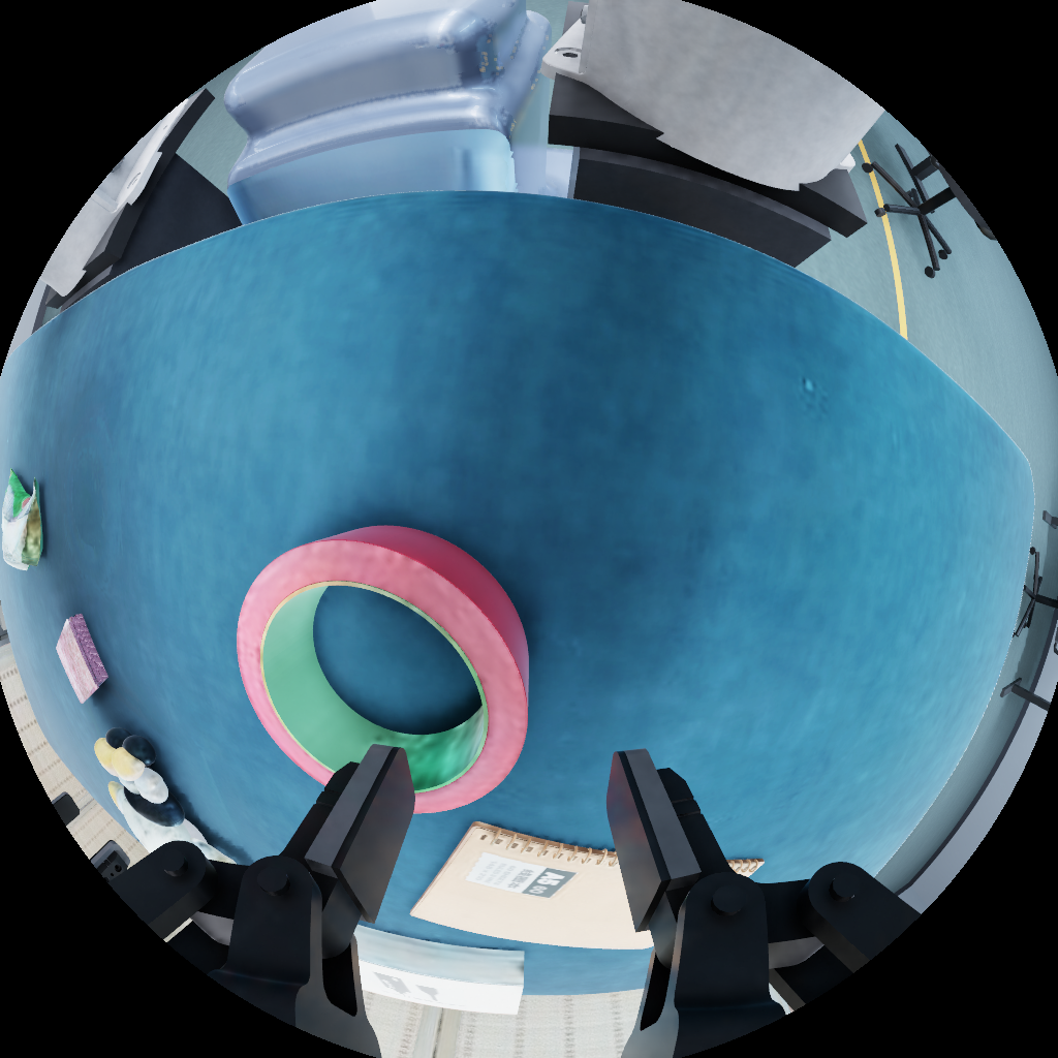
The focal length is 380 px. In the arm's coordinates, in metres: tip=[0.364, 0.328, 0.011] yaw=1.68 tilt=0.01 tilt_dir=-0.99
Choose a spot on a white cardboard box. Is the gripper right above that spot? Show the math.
White cardboard box: at (506, 957)
Spot straight below the gripper: (513, 716)
Gap right in the picture ≈ -0.015 m
Gap up in the picture ≈ -0.303 m
Picture right, in the arm's axes = (cos(yaw), sin(yaw)) = (cos(1.68), sin(1.68)) = (-0.109, 0.994)
Picture up, in the arm's axes = (-sin(yaw), cos(yaw)) = (-0.994, -0.109)
Move = gap right · picture right + gap up · picture up = -0.015 · (-0.109, 0.994) + (-0.303) · (-0.994, -0.109) = (0.303, 0.018) m
New position = tip + move = (0.364, 0.328) + (0.303, 0.018) = (0.667, 0.346) m
Distance to move = √(0.303² + 0.018²) = 0.304 m
Lined up (within 0.02 m)? 0.304 ≥ 0.02, so no
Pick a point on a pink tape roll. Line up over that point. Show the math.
Pink tape roll: at (475, 620)
Spot straight below the gripper: (513, 716)
Gap right in the picture ≈ -0.009 m
Gap up in the picture ≈ 0.030 m
Picture right, in the arm's axes = (cos(yaw), sin(yaw)) = (cos(1.68), sin(1.68)) = (-0.109, 0.994)
Picture up, in the arm's axes = (-sin(yaw), cos(yaw)) = (-0.994, -0.109)
Move = gap right · picture right + gap up · picture up = -0.009 · (-0.109, 0.994) + 0.030 · (-0.994, -0.109) = (-0.029, -0.012) m
New position = tip + move = (0.364, 0.328) + (-0.029, -0.012) = (0.335, 0.316) m
Distance to move = √((-0.029)² + (-0.012)²) = 0.031 m
Lined up already (within 0.02 m)? 0.031 ≥ 0.02, so no
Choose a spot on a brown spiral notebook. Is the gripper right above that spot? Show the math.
Brown spiral notebook: at (479, 896)
Spot straight below the gripper: (513, 716)
Gap right in the picture ≈ -0.026 m
Gap up in the picture ≈ -0.177 m
Picture right, in the arm's axes = (cos(yaw), sin(yaw)) = (cos(1.68), sin(1.68)) = (-0.109, 0.994)
Picture up, in the arm's axes = (-sin(yaw), cos(yaw)) = (-0.994, -0.109)
Move = gap right · picture right + gap up · picture up = -0.026 · (-0.109, 0.994) + (-0.177) · (-0.994, -0.109) = (0.179, -0.007) m
New position = tip + move = (0.364, 0.328) + (0.179, -0.007) = (0.543, 0.321) m
Distance to move = √(0.179² + (-0.007)²) = 0.179 m
Lined up (within 0.02 m)? 0.179 ≥ 0.02, so no
